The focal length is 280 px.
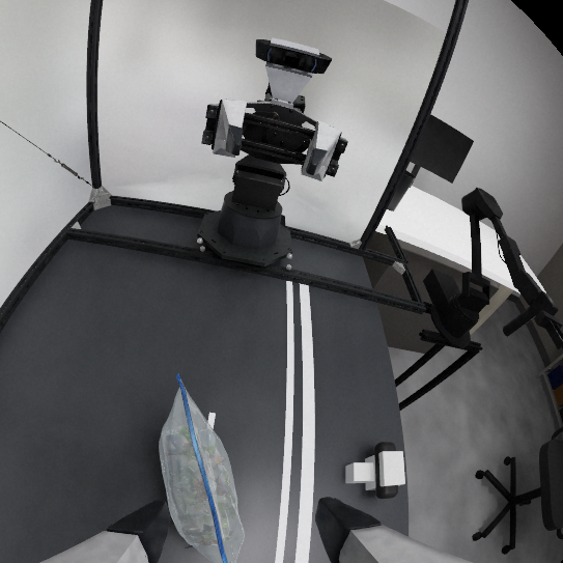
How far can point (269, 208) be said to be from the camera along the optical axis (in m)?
0.56

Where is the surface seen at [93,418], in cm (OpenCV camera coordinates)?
(-25.3, 18.7, 29.6)

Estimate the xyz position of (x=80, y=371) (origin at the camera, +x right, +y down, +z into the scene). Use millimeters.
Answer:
(-299, 133, 335)

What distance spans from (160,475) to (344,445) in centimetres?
27.4

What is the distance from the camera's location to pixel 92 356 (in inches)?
14.16

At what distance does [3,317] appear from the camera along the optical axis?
1.053 ft

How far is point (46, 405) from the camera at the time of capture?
0.28 meters

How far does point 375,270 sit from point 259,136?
3.612 ft

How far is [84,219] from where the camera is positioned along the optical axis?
0.57 m

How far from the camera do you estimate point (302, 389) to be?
1.423 ft

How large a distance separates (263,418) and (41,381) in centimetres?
34.8

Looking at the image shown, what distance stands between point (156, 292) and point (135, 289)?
1.62 inches

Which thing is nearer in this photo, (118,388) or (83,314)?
(118,388)

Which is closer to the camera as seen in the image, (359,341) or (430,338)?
(359,341)

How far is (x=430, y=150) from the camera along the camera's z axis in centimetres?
131.8

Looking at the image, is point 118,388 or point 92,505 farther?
point 118,388

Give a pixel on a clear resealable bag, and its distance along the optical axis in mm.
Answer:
[212,510], 166 mm

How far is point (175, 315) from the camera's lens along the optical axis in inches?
18.25
